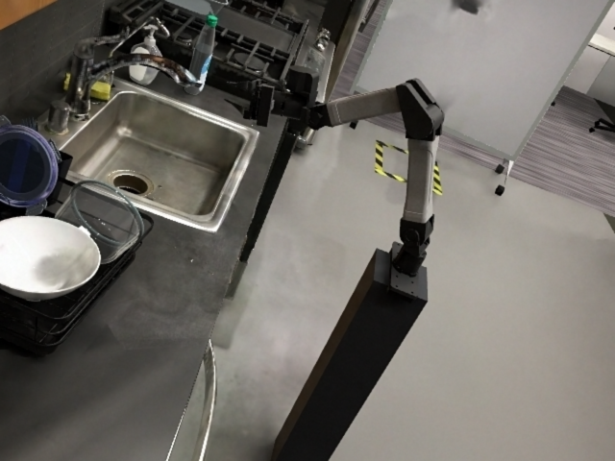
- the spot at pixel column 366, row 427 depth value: 2.22 m.
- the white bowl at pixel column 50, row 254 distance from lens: 1.02 m.
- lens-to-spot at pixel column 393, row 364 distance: 2.54 m.
